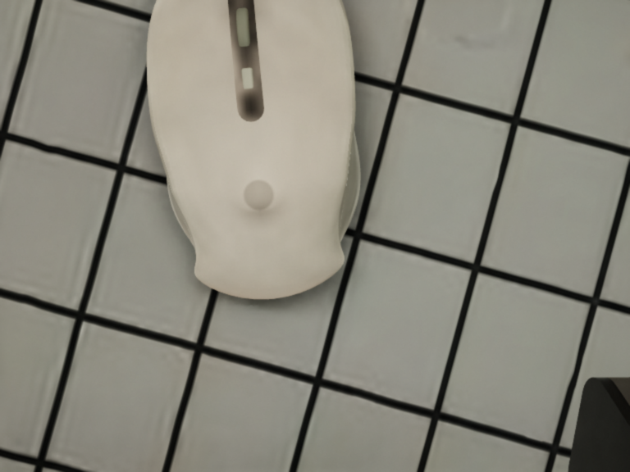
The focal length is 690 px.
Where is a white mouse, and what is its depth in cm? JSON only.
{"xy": [257, 148], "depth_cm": 17.9}
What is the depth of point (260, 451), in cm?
21.2
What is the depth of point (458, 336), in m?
0.212
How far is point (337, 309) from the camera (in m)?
0.212
